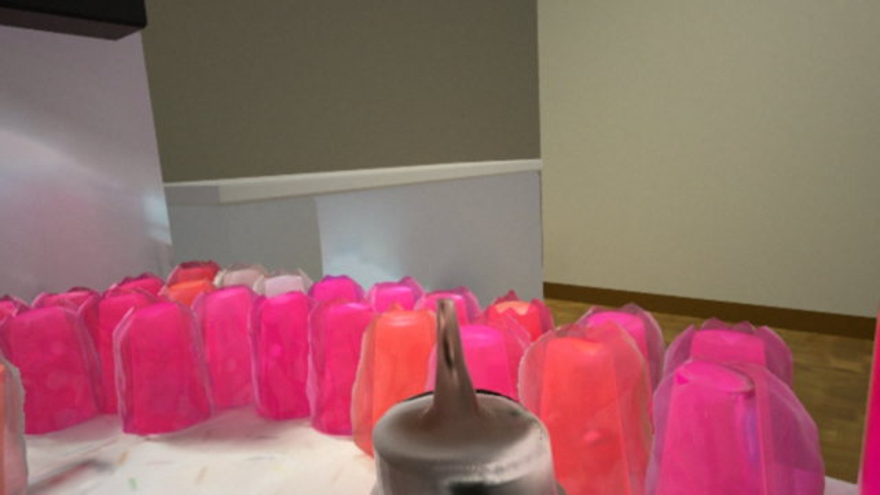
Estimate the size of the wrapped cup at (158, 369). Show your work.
Real size ≈ 13.0 cm
Endpoints: (147, 306), (170, 433)
Size in pixels = √((170 - 147)² + (433 - 306)²) = 129 px
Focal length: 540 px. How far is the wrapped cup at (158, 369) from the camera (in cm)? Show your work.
Depth = focal length · real size / size in pixels = 540 · 13.0 / 129 = 54.4 cm
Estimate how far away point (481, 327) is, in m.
0.445
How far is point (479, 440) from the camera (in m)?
0.113
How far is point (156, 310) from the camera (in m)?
0.557
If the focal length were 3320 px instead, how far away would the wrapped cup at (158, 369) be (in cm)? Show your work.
Depth = focal length · real size / size in pixels = 3320 · 13.0 / 129 = 334.6 cm
